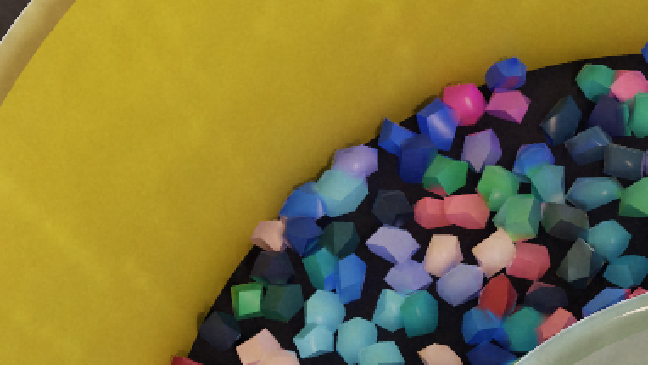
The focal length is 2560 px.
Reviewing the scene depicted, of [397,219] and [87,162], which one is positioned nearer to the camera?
[87,162]

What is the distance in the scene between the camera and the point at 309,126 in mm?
349

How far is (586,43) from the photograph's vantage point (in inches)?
13.92

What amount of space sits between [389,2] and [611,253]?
4.5cm

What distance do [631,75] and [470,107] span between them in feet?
0.074

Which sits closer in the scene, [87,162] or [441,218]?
[87,162]

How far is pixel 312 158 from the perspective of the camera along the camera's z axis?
1.156ft

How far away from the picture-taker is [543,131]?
0.349 meters

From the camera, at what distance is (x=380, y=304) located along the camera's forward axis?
34.1 cm

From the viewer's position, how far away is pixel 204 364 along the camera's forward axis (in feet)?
1.132

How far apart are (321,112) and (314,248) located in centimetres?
1.8

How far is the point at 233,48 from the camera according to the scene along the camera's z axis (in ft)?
1.093

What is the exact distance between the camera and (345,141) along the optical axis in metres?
0.354

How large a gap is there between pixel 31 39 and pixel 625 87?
86mm

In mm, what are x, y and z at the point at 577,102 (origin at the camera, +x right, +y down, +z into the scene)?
(35, -11, 353)

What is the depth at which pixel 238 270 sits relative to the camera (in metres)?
0.351

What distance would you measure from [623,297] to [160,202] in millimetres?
62

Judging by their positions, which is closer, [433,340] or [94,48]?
[94,48]

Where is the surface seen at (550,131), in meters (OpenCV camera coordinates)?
(0.031, -0.007, 0.349)

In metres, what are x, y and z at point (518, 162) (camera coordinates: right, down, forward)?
(0.026, -0.003, 0.346)

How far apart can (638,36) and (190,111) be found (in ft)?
0.211
